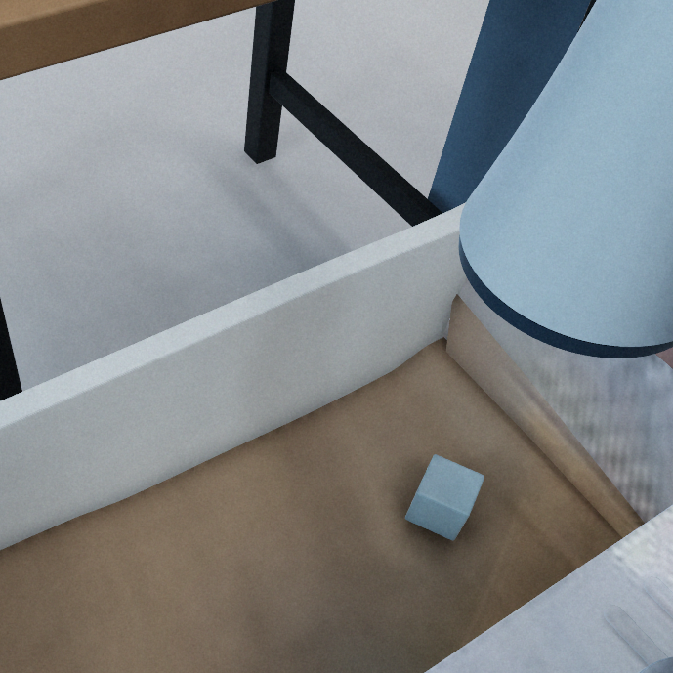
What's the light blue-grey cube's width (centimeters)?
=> 2.4cm
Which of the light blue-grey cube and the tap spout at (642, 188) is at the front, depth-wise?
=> the tap spout
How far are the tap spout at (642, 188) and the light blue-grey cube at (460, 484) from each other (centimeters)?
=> 25.2cm
